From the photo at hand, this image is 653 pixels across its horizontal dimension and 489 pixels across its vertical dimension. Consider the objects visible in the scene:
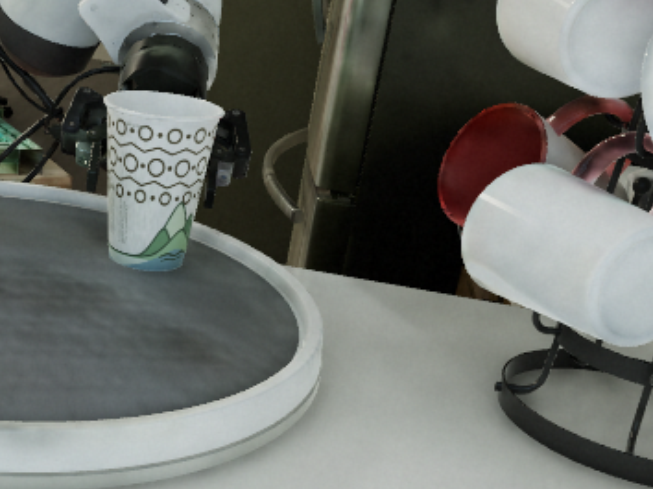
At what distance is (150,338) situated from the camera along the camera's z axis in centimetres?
70.7

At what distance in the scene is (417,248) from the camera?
1881 mm

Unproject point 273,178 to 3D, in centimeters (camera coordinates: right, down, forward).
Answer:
(-10.2, -12.6, 212.2)

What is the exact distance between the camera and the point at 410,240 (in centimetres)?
187.8

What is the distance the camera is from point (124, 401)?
2.017 feet

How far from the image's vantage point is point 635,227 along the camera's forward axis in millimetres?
624

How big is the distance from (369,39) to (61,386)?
1257 mm

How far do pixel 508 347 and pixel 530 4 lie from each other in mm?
291

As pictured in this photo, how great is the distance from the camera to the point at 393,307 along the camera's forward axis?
926 millimetres

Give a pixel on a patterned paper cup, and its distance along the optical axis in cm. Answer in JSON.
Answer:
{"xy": [165, 144], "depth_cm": 78.7}

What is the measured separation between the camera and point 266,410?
2.105ft

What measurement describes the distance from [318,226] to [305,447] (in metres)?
1.23

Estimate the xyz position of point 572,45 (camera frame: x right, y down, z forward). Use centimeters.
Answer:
(14.0, -11.3, 66.5)

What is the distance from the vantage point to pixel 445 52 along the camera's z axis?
1.79 m

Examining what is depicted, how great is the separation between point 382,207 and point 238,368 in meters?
1.19
